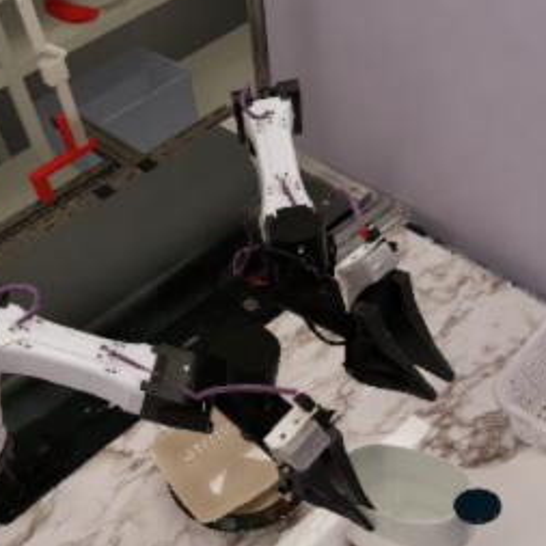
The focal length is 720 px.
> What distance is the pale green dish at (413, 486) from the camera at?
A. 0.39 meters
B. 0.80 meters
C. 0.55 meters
B
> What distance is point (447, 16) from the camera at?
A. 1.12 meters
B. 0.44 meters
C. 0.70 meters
A
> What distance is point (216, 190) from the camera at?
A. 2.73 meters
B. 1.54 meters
B
